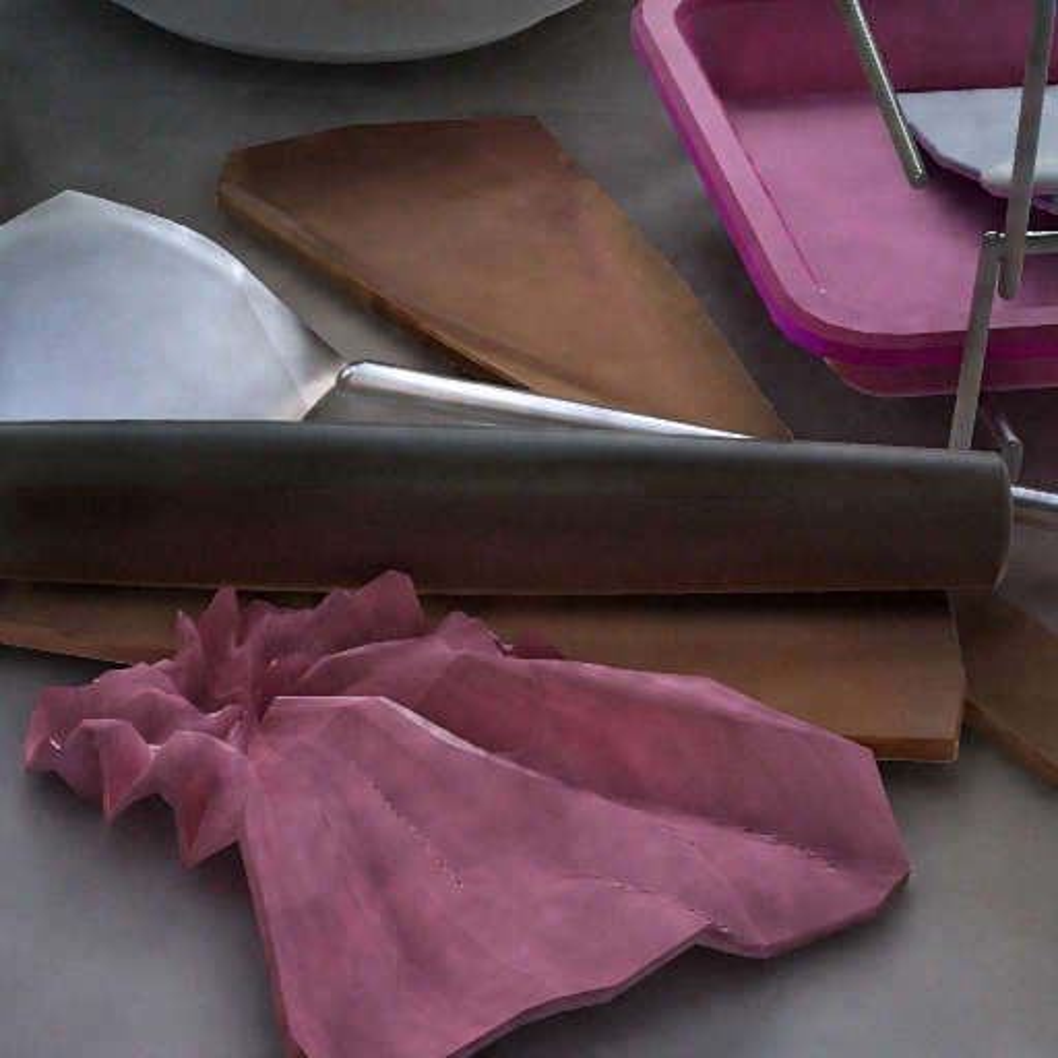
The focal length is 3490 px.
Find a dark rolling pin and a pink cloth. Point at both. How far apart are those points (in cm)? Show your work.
Dark rolling pin: at (391, 496), depth ≈ 61.6 cm
Pink cloth: at (476, 780), depth ≈ 58.2 cm
Difference in the image plane ≈ 5.0 cm
Depth difference = 61.6 − 58.2 = 3.4 cm
Straight-line distance = √(difference in the image plane² + depth difference²) = √(5.0² + 3.4²) = 6.0 cm
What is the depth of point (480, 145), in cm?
78.0
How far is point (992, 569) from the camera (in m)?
0.62
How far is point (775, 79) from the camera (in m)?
0.77
